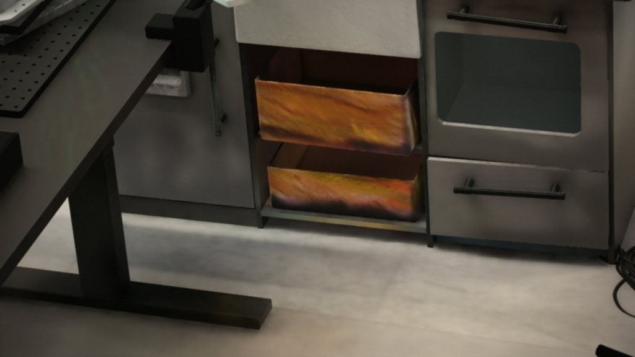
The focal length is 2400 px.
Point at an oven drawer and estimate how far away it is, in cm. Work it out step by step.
Position in the image: (544, 199)
Opposite edges: (428, 194), (608, 209)
Size in pixels = sqrt((608 - 428)^2 + (209 - 194)^2) = 181 px
Physical size ≈ 33.4 cm
Depth = focal length * physical size / size in pixels = 2400 * 33.4 / 181 = 442.9 cm
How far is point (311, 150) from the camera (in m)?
4.751
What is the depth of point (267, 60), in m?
4.537
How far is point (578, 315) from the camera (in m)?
4.292
